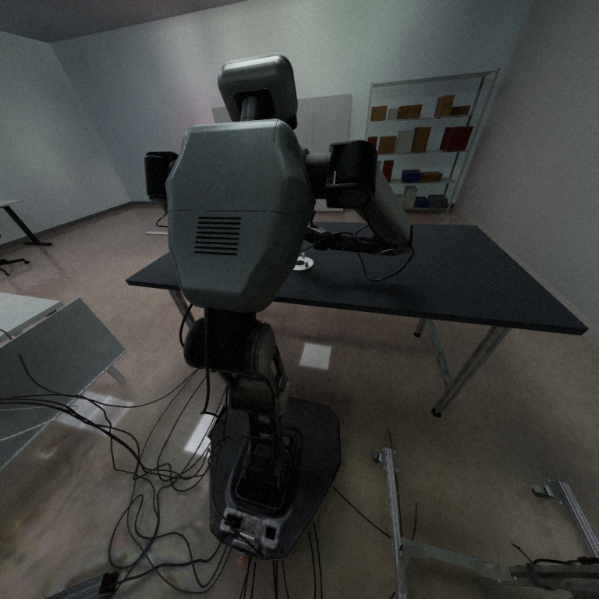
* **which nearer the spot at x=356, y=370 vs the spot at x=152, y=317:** spot at x=356, y=370
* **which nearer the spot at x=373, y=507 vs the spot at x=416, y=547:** spot at x=416, y=547
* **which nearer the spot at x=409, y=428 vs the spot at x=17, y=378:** spot at x=17, y=378
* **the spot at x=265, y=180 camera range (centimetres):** 41
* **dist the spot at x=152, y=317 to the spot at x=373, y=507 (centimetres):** 234
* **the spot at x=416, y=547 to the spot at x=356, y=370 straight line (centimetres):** 87
